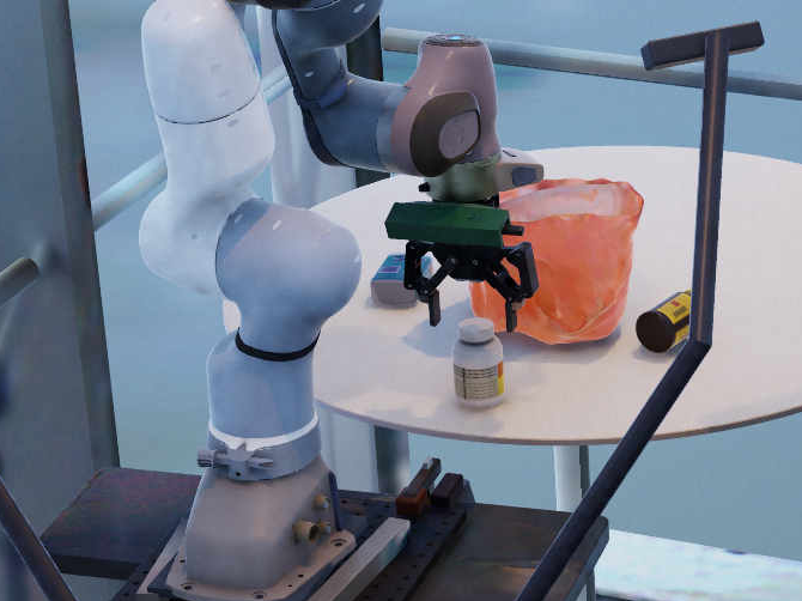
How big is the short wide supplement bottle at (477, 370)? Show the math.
Physical size ≈ 7.5 cm
Endpoints: (476, 342), (480, 406)
Size in pixels = √((480 - 476)² + (406 - 342)²) = 64 px
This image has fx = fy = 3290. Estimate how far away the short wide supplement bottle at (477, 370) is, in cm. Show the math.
Distance = focal length · physical size / size in pixels = 3290 · 7.5 / 64 = 385.5 cm
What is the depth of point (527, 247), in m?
3.662
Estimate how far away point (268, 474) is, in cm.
341.5
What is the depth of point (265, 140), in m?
3.266
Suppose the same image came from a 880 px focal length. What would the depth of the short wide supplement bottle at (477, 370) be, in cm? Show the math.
Distance = focal length · physical size / size in pixels = 880 · 7.5 / 64 = 103.1 cm
